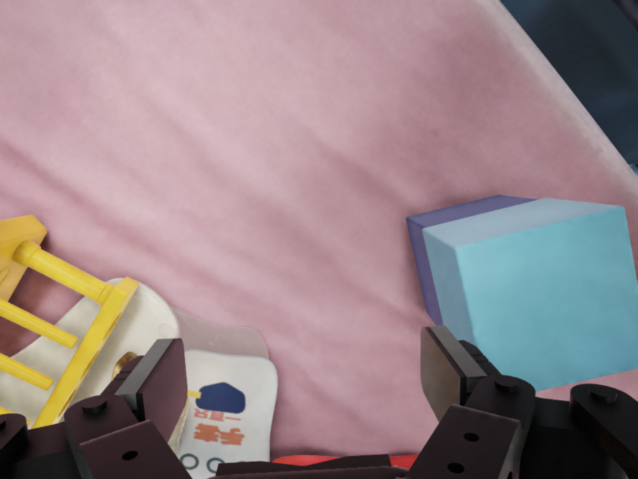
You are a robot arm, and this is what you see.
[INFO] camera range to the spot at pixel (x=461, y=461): 7 cm.
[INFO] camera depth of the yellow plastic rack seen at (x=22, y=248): 30 cm.
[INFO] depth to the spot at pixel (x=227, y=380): 34 cm.
